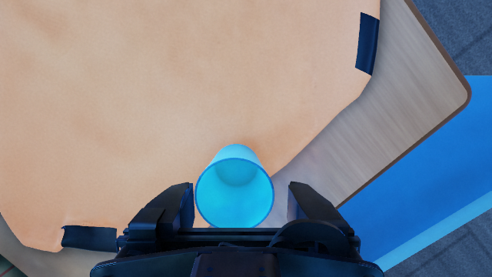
Question: Give the distance from the end effector fingertips to the blue cup.
Answer: 2.9 cm

Question: Give the end-effector-frame move to the surface at (157, 33), all three parts.
Answer: 5.4 cm left, 9.7 cm up, 3.9 cm forward

Question: Determine the lateral and vertical displacement of the end effector required to align it with the surface at (221, 38) in the gripper's frame.
Answer: 1.3 cm left, 9.4 cm up

Question: How far does the surface at (221, 38) lie from the point of view of this shot?
Answer: 18.4 cm

Question: lateral delta fingertips to the surface at (244, 198)
Answer: 0.2 cm right

